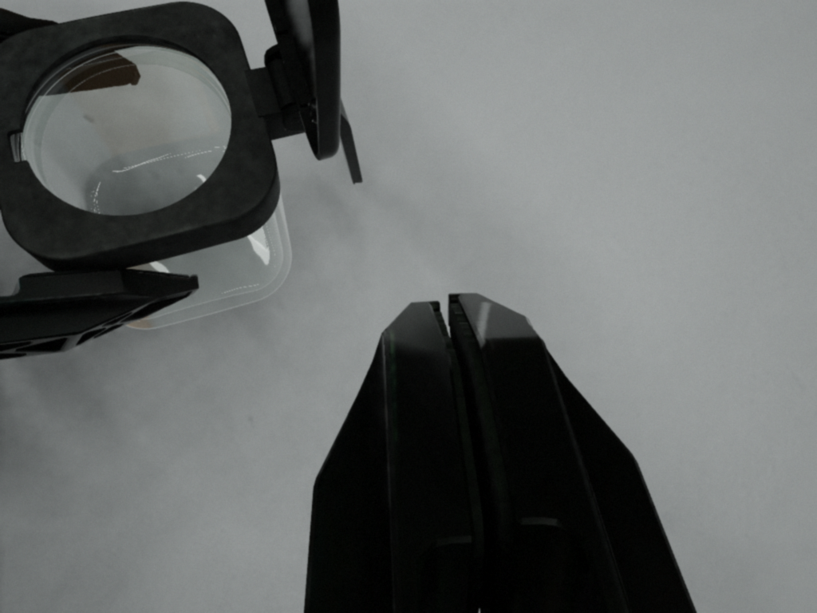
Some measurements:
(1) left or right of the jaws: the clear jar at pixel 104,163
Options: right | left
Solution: left
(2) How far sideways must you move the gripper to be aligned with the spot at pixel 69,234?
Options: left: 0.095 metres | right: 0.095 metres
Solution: left: 0.095 metres
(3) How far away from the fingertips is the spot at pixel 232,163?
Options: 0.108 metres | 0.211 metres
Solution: 0.108 metres
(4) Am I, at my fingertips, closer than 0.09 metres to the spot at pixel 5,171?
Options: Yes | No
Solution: No
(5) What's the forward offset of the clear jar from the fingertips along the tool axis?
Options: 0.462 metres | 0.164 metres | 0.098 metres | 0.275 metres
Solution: 0.164 metres
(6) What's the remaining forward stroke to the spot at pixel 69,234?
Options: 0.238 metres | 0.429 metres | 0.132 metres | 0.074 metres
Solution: 0.074 metres
